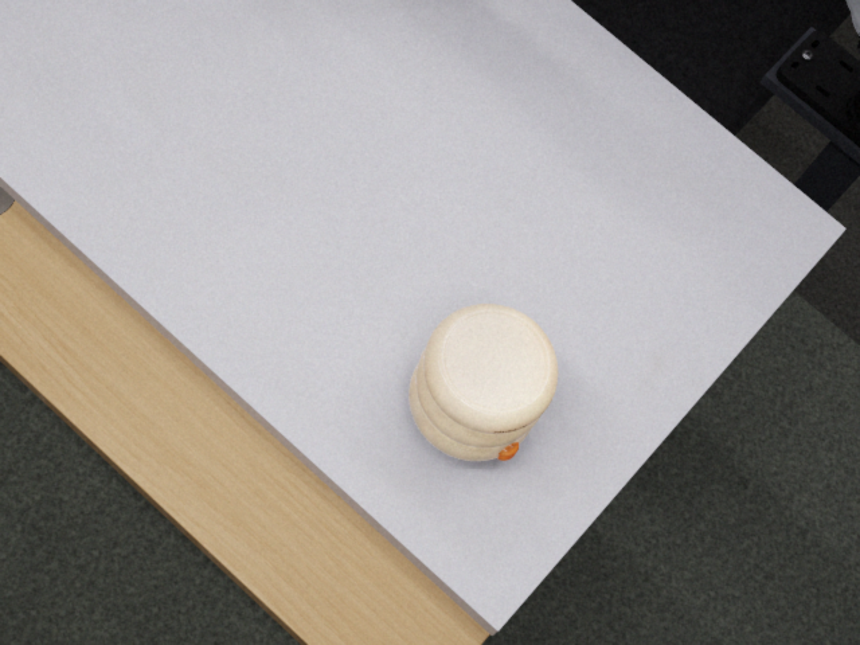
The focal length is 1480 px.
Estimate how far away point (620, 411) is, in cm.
122.1
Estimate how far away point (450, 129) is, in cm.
129.9
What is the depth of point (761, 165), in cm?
134.4
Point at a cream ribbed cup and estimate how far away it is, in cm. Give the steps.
Pixel: (477, 371)
Edge pixels: (447, 455), (519, 312)
Size in pixels = sqrt((519 - 447)^2 + (455 - 312)^2) = 160 px
Physical size: about 12.7 cm
Distance from the camera = focal length * physical size / size in pixels = 1480 * 12.7 / 160 = 117.5 cm
